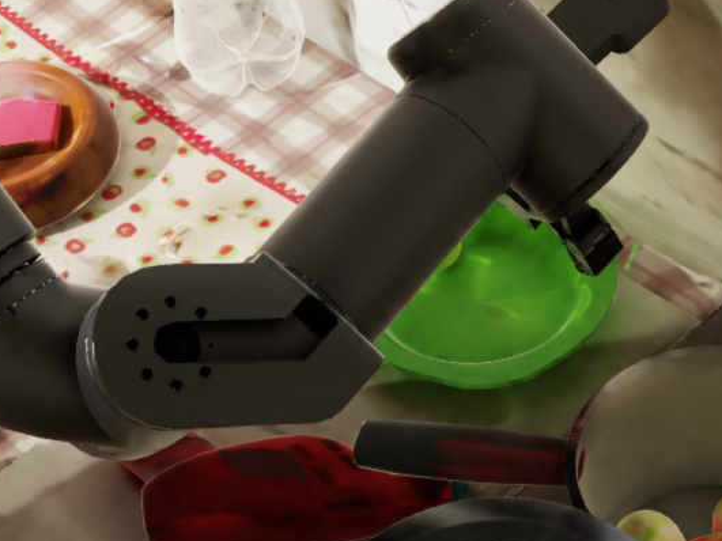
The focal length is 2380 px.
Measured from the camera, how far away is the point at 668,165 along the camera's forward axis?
1.737 meters

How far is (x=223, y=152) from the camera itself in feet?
6.270

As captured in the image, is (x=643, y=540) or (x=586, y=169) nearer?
(x=586, y=169)

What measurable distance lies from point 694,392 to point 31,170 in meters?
0.634

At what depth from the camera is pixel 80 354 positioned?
109.9 cm

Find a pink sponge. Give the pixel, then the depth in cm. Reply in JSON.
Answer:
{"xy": [25, 125], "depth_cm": 190.1}

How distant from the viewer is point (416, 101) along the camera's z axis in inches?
47.56

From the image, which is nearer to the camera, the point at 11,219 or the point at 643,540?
the point at 11,219

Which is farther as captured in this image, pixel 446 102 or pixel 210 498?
pixel 210 498

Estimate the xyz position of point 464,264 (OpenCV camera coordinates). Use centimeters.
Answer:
(7.8, -0.5, 178.7)

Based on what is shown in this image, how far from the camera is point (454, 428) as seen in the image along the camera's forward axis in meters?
1.466

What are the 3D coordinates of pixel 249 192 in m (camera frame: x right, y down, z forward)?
(-0.088, -0.062, 1.876)

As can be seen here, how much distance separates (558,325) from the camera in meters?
1.731

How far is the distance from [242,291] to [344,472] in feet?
1.676

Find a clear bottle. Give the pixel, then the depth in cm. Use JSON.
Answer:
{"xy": [256, 42], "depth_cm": 189.9}

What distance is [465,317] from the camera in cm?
174.9

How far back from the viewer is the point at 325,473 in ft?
5.240

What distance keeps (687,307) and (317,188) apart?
0.613 meters

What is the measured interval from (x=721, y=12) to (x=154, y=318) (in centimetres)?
62.5
